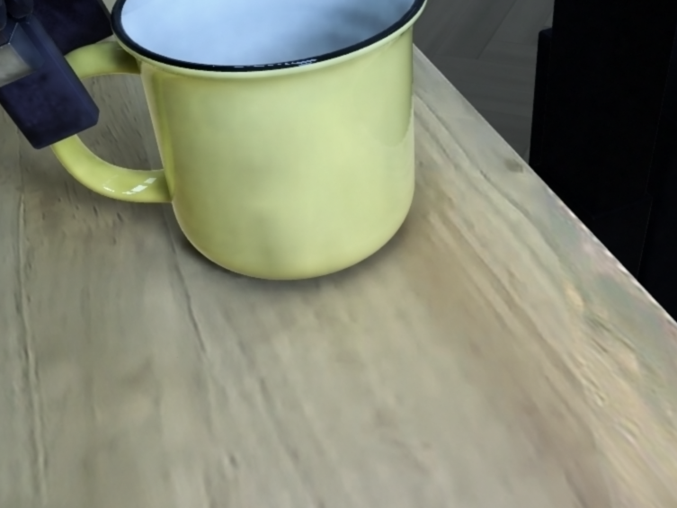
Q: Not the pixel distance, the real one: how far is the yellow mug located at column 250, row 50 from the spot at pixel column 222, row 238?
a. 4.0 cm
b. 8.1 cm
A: b. 8.1 cm
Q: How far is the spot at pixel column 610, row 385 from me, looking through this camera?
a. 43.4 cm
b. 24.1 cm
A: b. 24.1 cm
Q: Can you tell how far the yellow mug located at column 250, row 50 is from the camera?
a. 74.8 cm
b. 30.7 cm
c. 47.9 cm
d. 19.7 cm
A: b. 30.7 cm
